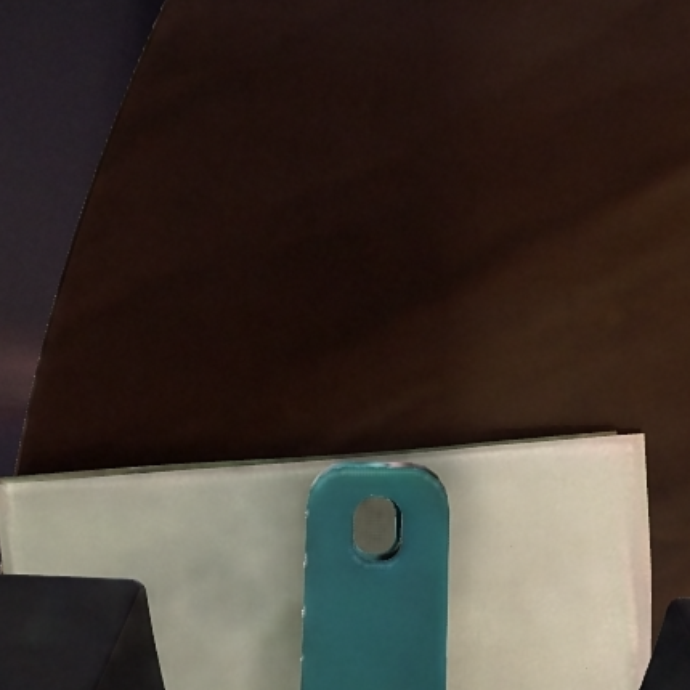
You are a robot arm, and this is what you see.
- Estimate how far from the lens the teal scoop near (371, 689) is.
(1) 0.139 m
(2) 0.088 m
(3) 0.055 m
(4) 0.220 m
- (1)
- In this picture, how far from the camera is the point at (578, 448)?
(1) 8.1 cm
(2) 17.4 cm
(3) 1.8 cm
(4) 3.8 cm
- (2)
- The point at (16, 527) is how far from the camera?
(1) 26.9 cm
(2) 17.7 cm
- (2)
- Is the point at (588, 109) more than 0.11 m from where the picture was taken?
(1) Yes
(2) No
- (1)
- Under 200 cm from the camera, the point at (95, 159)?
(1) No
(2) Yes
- (2)
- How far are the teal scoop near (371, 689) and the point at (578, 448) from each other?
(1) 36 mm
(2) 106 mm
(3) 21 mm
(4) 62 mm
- (4)
